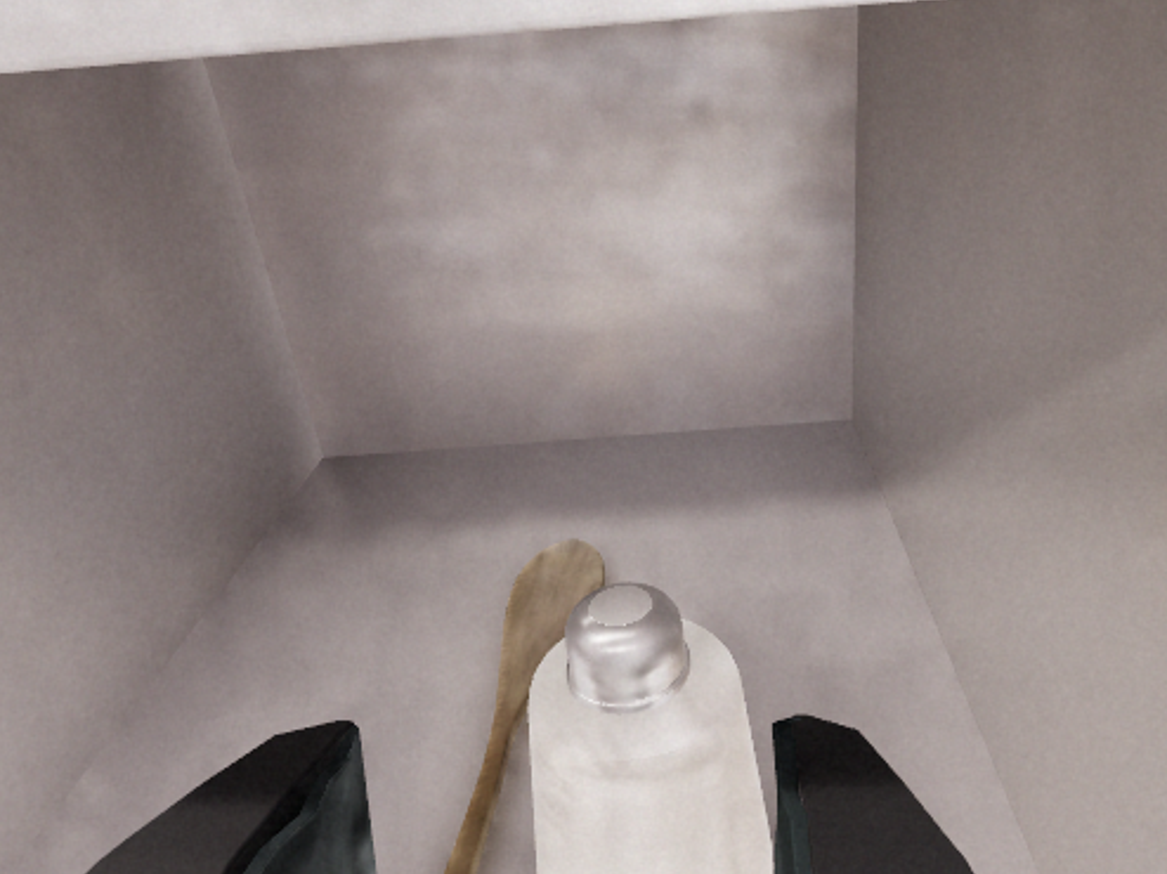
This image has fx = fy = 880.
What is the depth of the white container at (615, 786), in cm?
16.4
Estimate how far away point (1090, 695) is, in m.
0.154
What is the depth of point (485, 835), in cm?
20.1
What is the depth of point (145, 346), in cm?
26.7
